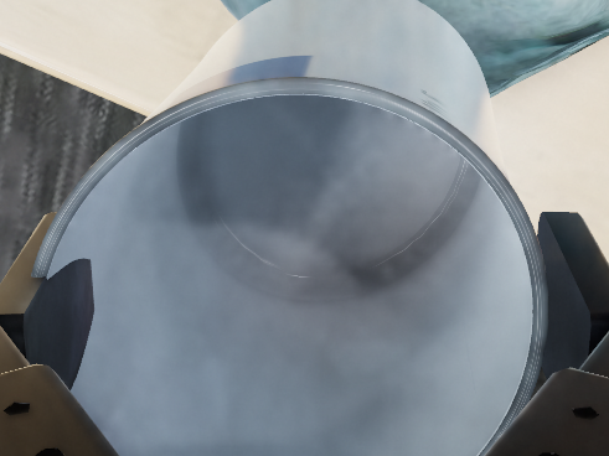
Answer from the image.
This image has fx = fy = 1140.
Operator: What distance is there between the spot at pixel 600,232 and the spot at pixel 163,231 in cm? Don't use digits.
Robot: Twenty centimetres
Operator: please estimate depth for the spot at pixel 138,393
Answer in cm. Don't use digits.
Robot: Nineteen centimetres
Operator: I'm trying to figure out if the spot at pixel 600,232 or the spot at pixel 283,238 is closer to the camera. Which?
Robot: The spot at pixel 283,238
